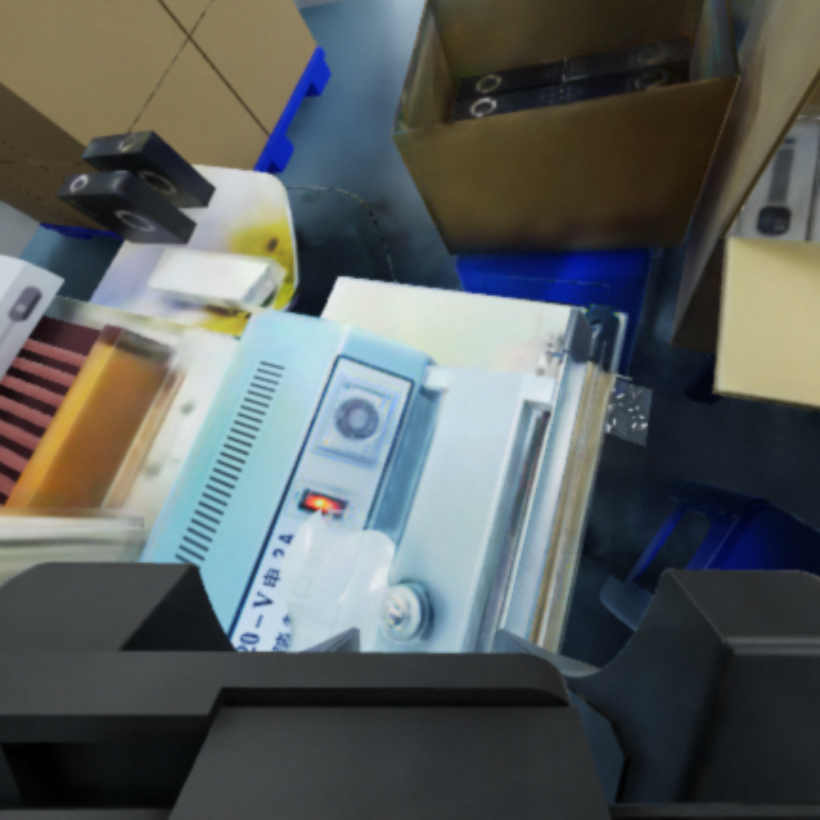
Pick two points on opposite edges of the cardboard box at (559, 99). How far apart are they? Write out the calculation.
Physical span ≈ 34.5 cm
Opposite edges: (393, 118), (740, 80)
Apparent span = √((740 − 393)² + (118 − 80)²) = 349 px
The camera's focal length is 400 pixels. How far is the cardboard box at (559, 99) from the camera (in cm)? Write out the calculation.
Distance from the camera = focal length × physical span ÷ apparent span = 400 × 34.5 ÷ 349 = 39.5 cm
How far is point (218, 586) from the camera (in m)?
0.27
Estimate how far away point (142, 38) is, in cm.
114.4
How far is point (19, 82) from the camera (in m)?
0.94
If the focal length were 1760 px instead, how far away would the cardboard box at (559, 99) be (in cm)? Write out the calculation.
Distance from the camera = focal length × physical span ÷ apparent span = 1760 × 34.5 ÷ 349 = 174.0 cm
